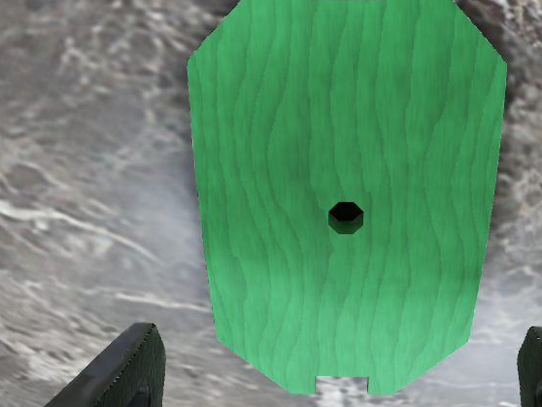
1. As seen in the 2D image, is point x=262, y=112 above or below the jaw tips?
Above.
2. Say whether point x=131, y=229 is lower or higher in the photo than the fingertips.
Higher.
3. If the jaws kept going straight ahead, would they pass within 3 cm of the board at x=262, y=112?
Nope.
